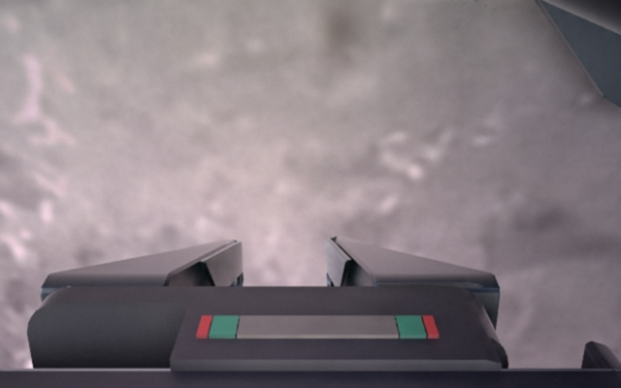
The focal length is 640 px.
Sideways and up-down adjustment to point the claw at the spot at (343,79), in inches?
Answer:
0.6 inches right; 1.9 inches up.
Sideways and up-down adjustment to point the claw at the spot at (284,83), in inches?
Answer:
0.0 inches left; 1.9 inches up.
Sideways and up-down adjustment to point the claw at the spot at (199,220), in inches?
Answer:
1.2 inches left; 0.0 inches up.
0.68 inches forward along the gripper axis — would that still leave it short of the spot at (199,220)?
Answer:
Yes.
